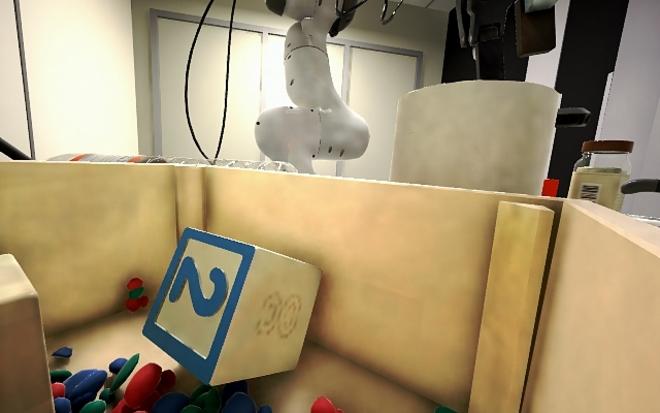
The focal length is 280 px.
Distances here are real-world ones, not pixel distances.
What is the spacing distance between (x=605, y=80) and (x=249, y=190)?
2221mm

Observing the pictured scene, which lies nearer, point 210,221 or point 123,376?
point 123,376

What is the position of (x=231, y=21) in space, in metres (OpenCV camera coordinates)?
(-0.223, -0.420, 0.626)

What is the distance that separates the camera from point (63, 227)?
0.086m

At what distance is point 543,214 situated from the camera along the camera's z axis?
4.8 cm

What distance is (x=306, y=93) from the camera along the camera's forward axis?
0.616m

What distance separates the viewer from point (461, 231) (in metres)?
0.063

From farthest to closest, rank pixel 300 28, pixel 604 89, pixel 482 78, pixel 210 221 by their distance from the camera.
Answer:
pixel 604 89 > pixel 300 28 > pixel 482 78 > pixel 210 221

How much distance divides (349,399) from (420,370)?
20 millimetres

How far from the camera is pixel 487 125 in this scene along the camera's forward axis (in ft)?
0.383

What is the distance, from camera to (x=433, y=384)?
7.1 centimetres

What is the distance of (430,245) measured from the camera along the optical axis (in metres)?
0.067

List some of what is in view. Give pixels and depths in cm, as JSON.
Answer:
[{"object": "small wooden block", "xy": [244, 292], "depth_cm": 6.0}, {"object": "small green pellet", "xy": [133, 294], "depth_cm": 10.0}]

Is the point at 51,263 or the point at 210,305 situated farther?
the point at 51,263

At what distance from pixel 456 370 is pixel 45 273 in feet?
0.393

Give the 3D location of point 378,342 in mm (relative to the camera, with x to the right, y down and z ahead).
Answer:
(14, 38, 78)

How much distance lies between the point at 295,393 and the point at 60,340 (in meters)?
0.077

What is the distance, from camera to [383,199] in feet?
0.240
